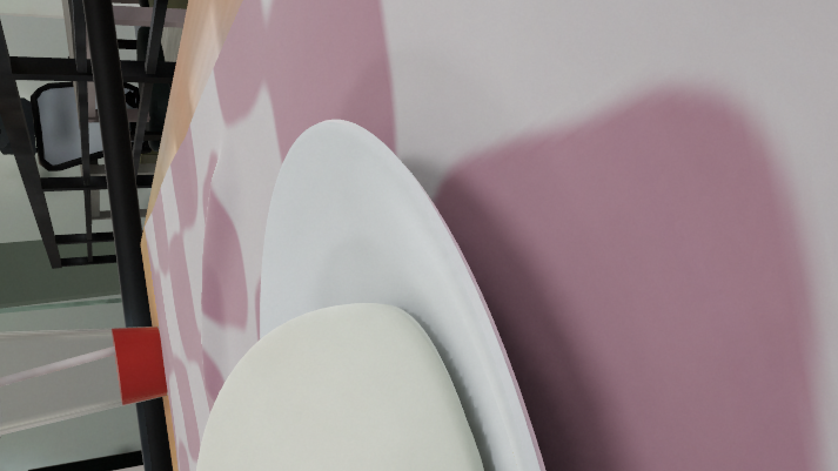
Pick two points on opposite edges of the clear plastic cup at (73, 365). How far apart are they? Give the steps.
Actual size ≈ 7.9 cm
Opposite edges: (69, 329), (80, 415)
Apparent size = √((80 - 69)² + (415 - 329)²) = 87 px
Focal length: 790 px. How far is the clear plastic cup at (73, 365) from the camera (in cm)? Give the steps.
Depth = focal length × actual size / apparent size = 790 × 7.9 / 87 = 71.7 cm
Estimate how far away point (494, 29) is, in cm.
11.5
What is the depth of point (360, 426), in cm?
11.6
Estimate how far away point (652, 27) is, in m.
0.085
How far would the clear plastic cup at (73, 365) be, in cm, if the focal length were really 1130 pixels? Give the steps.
Depth = focal length × actual size / apparent size = 1130 × 7.9 / 87 = 102.6 cm
